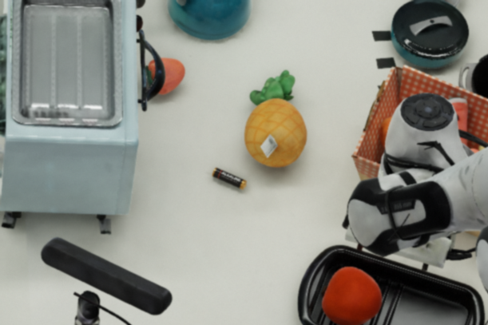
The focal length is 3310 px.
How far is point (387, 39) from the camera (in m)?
4.856
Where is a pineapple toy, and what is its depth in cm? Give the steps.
Location: (284, 131)
Opposite edges: (245, 127), (301, 114)
Size in pixels = √((301 - 245)² + (127 - 114)²) = 57 px
True size ≈ 8.1 cm
Depth = focal length × true size / size in pixels = 3310 × 8.1 / 57 = 470.4 cm
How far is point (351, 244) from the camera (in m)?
4.646
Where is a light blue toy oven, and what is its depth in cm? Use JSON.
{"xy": [34, 182], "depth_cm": 450.6}
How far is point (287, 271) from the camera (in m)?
4.606
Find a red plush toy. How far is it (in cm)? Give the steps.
Location: (346, 307)
Opposite edges: (334, 322), (369, 275)
Size in pixels = √((369 - 334)² + (322 - 275)²) = 59 px
True size ≈ 8.1 cm
Depth = focal length × true size / size in pixels = 3310 × 8.1 / 59 = 454.4 cm
